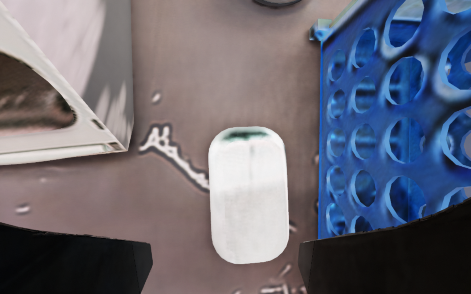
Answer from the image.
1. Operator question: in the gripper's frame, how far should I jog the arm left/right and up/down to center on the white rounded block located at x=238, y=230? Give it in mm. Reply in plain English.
Aligning the claw with the white rounded block located at x=238, y=230 in the gripper frame takes 7 mm right and 36 mm down.
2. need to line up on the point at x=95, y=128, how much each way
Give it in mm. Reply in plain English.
For a straight-on approach to the point at x=95, y=128, shift the end effector 81 mm left and 41 mm up.
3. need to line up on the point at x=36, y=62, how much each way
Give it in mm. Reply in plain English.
For a straight-on approach to the point at x=36, y=62, shift the end effector 79 mm left and 75 mm up.
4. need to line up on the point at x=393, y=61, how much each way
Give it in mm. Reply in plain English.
For a straight-on approach to the point at x=393, y=61, shift the end effector 84 mm right and 77 mm up.
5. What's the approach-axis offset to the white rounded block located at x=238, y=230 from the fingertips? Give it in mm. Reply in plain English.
The remaining forward travel before the fingers are even with the white rounded block located at x=238, y=230 is 55 mm.
